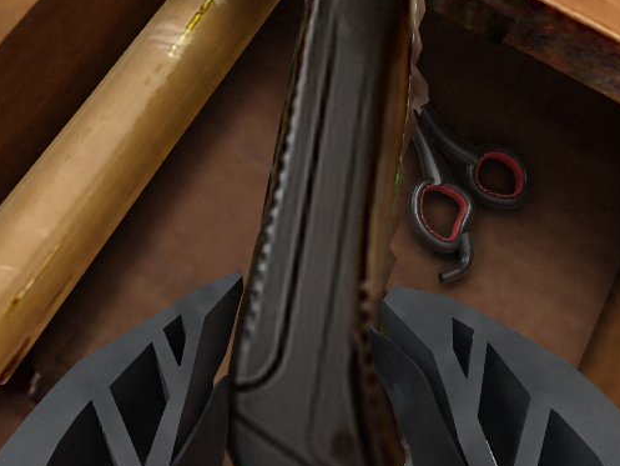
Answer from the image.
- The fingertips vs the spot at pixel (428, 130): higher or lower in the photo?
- The fingertips are lower in the photo.
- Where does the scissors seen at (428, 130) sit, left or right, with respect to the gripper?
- I'd say right.
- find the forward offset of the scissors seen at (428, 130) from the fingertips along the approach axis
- About 174mm.
